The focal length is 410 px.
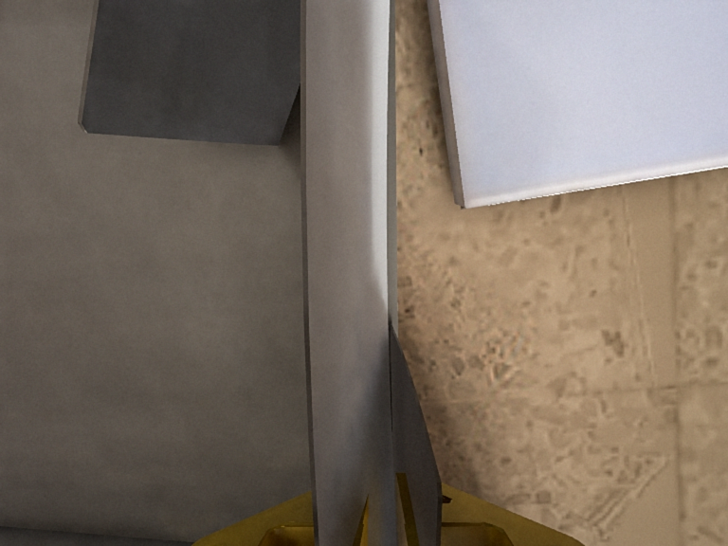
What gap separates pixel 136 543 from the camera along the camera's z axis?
0.452 ft

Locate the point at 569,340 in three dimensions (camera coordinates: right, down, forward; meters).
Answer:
(0.089, 0.030, 0.178)

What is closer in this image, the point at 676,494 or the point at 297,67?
the point at 297,67

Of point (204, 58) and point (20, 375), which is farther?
point (20, 375)

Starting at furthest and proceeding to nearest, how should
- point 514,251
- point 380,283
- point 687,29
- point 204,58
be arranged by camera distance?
point 514,251
point 687,29
point 380,283
point 204,58

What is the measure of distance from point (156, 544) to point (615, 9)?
8.90 inches

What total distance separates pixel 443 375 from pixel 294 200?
0.387ft

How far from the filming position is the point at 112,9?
43mm

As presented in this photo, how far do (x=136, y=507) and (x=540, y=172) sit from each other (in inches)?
6.99

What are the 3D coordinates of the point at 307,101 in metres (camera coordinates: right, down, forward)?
(-0.005, -0.015, 0.035)

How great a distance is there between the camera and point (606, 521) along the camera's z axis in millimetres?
195

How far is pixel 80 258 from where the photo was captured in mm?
122

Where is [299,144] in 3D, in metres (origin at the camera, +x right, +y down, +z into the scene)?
(-0.017, -0.034, 0.109)

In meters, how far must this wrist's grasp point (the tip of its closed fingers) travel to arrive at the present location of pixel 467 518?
0.027

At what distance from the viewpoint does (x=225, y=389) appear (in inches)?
4.89

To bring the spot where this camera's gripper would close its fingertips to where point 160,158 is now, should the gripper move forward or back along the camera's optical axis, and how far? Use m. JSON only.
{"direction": "forward", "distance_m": 0.026}

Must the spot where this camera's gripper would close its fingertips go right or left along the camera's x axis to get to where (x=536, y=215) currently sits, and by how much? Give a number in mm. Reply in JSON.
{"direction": "right", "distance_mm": 67}

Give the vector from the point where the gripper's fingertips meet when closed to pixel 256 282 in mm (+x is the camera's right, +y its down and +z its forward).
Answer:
(-35, -45, 28)

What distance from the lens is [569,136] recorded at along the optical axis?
13.5cm

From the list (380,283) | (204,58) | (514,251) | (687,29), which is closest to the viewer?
(204,58)

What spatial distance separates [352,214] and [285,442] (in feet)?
0.302

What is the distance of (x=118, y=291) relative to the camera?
12.3cm

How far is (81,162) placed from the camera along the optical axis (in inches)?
4.63

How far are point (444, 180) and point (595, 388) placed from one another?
0.114 meters

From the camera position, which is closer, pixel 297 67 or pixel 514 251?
pixel 297 67

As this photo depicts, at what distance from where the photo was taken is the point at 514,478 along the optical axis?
197 millimetres

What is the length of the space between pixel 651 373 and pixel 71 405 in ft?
0.731
